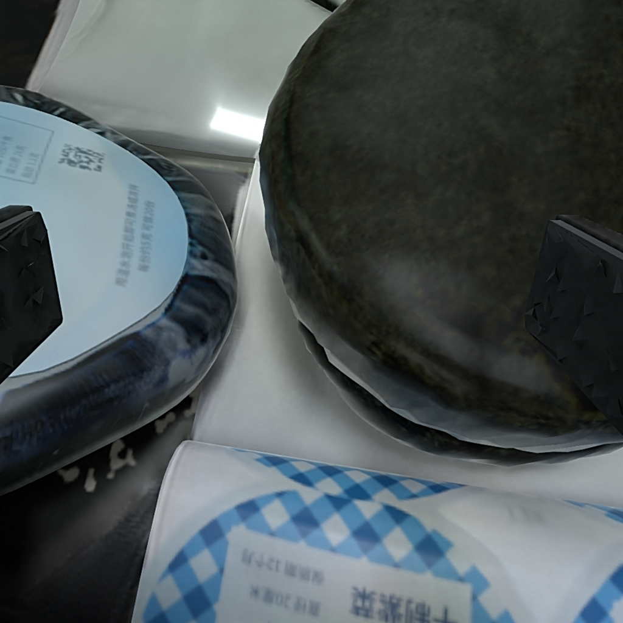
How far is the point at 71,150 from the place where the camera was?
232 millimetres

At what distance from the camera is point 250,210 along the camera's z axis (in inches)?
11.10

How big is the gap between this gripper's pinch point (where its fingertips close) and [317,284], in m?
0.051

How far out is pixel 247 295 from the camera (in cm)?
26.5

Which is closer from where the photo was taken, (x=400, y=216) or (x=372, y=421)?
(x=400, y=216)

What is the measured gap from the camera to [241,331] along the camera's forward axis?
10.16 inches

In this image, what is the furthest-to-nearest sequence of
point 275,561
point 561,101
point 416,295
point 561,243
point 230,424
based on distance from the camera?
point 230,424 → point 275,561 → point 561,101 → point 416,295 → point 561,243

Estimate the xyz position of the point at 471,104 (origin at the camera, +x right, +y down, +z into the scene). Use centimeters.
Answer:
(5.1, -6.6, 15.7)

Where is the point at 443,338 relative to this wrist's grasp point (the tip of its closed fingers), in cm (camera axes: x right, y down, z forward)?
(3.8, 1.5, 3.7)

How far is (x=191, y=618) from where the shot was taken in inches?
6.81

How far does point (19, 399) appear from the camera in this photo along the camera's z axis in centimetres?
16.3

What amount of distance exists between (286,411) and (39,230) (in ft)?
0.572

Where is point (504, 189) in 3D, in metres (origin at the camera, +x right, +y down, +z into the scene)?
(0.058, -0.036, 0.148)

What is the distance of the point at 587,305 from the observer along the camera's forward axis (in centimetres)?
7.7

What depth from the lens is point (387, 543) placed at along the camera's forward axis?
0.181 m

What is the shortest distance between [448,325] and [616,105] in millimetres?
97

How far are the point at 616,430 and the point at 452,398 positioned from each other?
4.3 centimetres

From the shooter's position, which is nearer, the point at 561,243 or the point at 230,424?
the point at 561,243

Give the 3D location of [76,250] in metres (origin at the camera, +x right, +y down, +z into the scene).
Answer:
(-0.094, -0.024, 0.197)

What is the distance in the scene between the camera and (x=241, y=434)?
24.1 cm

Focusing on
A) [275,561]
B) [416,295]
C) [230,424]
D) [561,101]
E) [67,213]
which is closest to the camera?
[416,295]

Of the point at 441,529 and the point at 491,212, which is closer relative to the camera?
the point at 491,212

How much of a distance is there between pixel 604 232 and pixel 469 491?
0.153 metres

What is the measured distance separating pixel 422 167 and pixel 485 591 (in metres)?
0.147

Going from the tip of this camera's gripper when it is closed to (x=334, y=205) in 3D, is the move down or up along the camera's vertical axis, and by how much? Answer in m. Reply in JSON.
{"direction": "up", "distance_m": 0.024}

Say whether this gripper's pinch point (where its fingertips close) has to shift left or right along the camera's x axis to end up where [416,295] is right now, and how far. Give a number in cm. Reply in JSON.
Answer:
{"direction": "right", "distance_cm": 3.2}
